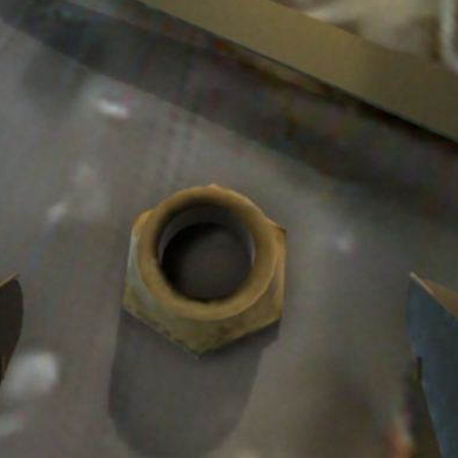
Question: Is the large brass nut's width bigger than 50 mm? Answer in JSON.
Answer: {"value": false}

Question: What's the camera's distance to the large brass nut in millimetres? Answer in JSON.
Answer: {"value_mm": 108}

